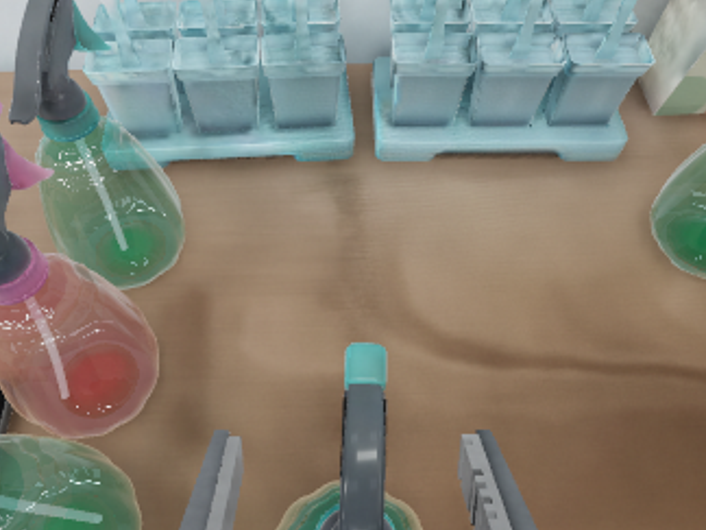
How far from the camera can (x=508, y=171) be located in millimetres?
499

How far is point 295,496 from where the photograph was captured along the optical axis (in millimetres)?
357

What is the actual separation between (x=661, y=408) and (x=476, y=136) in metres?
0.23

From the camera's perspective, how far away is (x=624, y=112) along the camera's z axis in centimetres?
54.0

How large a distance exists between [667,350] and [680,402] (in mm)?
36

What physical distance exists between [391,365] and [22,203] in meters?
0.31

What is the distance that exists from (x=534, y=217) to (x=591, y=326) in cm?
9.6

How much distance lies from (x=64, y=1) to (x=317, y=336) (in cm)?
24.6

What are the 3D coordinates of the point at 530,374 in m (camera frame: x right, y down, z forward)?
(0.115, 0.071, 0.404)

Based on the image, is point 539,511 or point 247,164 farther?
point 247,164

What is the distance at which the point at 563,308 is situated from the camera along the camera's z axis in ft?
1.42

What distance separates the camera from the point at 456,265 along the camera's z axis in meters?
0.45

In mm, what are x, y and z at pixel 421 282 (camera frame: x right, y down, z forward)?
(49, 12, 439)

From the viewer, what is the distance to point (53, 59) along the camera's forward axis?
0.30 meters

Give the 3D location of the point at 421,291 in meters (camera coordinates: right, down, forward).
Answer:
(0.048, 0.018, 0.435)

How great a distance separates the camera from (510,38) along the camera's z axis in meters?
0.45

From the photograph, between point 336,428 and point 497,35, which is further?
point 497,35

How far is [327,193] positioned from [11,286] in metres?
0.26

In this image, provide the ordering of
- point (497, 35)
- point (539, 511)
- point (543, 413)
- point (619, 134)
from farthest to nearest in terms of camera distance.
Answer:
1. point (619, 134)
2. point (497, 35)
3. point (543, 413)
4. point (539, 511)

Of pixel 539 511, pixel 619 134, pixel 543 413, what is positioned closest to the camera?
pixel 539 511

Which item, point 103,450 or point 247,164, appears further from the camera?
point 247,164

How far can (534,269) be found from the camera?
448 millimetres

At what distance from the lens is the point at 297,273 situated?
43.9cm
